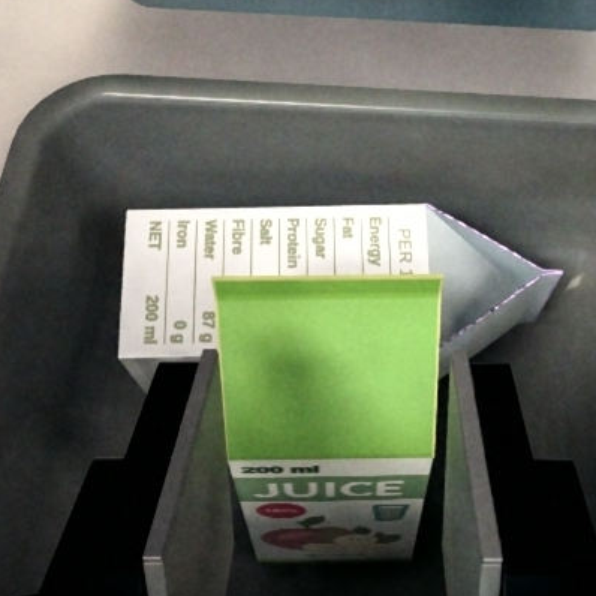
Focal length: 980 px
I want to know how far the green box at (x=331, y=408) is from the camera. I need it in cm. Roughly 16.8 cm.
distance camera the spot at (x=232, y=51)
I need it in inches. The depth is 9.6 in.
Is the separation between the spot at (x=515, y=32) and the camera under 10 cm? nope
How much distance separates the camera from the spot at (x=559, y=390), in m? I'd say 0.254 m.
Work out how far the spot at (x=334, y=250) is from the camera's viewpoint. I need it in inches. The depth is 9.1 in.
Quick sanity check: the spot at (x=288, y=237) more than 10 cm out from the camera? yep
